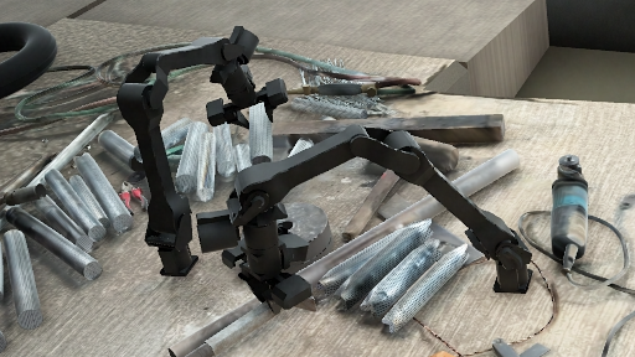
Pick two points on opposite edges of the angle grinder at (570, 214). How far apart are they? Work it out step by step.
Physical span ≈ 7.0 cm
Endpoints: (550, 214), (587, 215)
Span in the image = √((587 - 550)² + (215 - 214)²) = 37 px
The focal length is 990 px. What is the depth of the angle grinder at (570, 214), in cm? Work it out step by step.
Distance = focal length · physical span / span in the image = 990 · 7.0 / 37 = 187.3 cm
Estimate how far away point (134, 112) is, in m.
1.897
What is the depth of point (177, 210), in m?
2.007
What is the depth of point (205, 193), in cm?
232.6
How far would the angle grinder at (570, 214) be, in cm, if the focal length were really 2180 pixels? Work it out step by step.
Distance = focal length · physical span / span in the image = 2180 · 7.0 / 37 = 412.4 cm
